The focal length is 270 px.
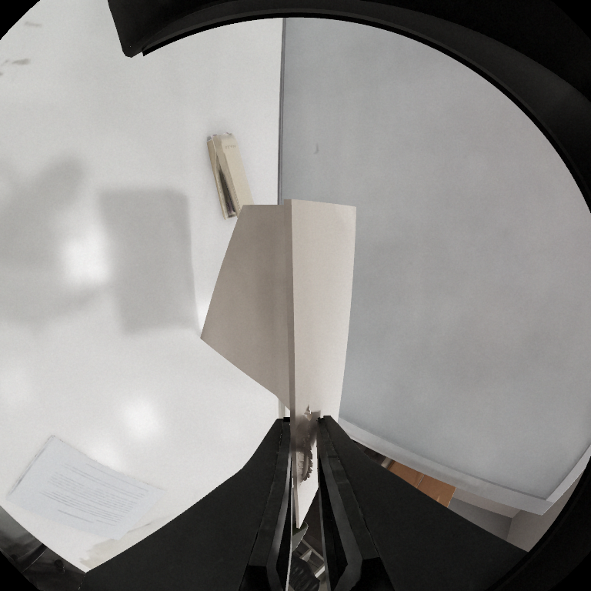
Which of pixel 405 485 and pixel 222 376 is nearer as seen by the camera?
pixel 405 485

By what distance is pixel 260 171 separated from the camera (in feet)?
1.086

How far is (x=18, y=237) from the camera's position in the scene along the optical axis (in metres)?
0.144

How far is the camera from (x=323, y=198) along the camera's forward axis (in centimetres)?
31.9

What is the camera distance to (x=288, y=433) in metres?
0.074

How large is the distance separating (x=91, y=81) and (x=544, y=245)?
44.9cm

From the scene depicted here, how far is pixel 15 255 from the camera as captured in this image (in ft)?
0.474

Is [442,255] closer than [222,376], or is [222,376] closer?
[442,255]

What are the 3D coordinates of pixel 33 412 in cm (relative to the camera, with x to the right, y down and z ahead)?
(-27.7, 12.3, 16.8)

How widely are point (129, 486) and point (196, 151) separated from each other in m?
0.450

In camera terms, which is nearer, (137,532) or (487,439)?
(487,439)

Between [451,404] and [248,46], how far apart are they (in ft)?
1.720

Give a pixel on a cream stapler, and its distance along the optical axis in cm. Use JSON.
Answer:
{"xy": [227, 176], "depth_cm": 26.6}

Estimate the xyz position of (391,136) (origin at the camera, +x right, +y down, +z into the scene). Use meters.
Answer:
(0.102, -0.169, 0.239)

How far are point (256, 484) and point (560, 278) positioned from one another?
0.898 feet

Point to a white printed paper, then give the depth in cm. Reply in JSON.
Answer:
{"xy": [108, 495], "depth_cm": 23.5}

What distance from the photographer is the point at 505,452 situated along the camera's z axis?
0.685ft

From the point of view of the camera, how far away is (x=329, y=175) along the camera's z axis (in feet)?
0.998

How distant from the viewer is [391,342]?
0.298m
